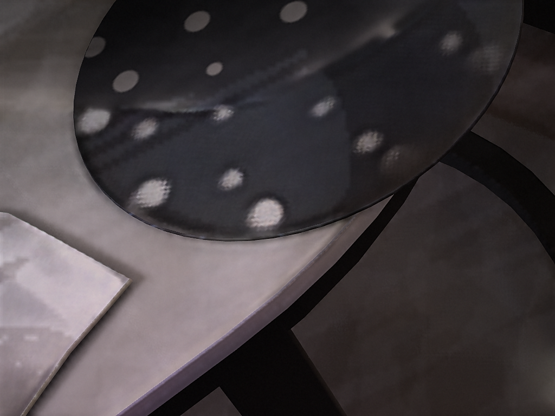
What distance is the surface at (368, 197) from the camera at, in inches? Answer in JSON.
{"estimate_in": 20.9}
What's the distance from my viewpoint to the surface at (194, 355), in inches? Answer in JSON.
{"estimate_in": 20.4}
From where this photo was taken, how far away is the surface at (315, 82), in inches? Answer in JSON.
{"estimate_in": 22.6}
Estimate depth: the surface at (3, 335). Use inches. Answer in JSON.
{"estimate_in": 21.7}
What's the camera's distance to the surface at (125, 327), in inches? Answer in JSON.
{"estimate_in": 21.2}
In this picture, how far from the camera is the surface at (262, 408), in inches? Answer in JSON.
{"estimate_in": 22.6}
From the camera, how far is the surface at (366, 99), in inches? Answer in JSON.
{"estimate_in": 22.0}
